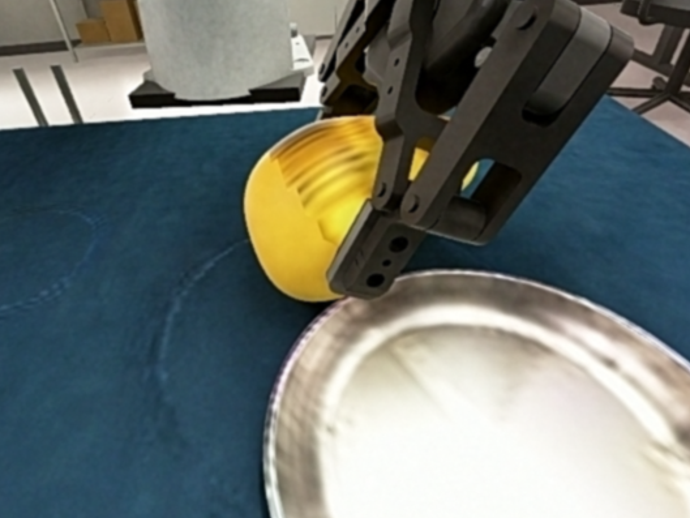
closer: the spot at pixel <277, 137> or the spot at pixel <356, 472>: The spot at pixel <356, 472>
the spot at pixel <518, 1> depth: 11 cm
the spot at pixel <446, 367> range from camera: 17 cm
